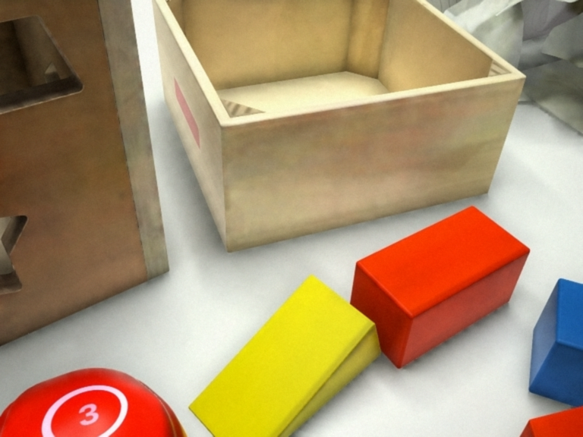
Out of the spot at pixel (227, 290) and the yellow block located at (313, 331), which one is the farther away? The spot at pixel (227, 290).
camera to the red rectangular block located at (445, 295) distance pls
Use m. 0.197 m.
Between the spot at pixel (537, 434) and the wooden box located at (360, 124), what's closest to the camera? The spot at pixel (537, 434).
